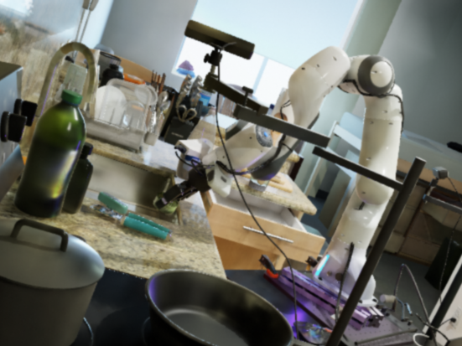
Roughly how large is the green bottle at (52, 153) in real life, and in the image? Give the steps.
Physical size ≈ 26.4 cm
Endpoints: (31, 216), (70, 103)
Apparent size = √((70 − 31)² + (216 − 103)²) = 120 px
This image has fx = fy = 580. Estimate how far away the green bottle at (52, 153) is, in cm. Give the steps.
Distance from the camera = focal length × physical size ÷ apparent size = 580 × 26.4 ÷ 120 = 127.6 cm
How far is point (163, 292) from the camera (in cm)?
104.2
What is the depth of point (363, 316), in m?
1.666
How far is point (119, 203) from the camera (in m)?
1.431
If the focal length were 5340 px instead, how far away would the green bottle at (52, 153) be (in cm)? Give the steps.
Distance from the camera = focal length × physical size ÷ apparent size = 5340 × 26.4 ÷ 120 = 1174.8 cm
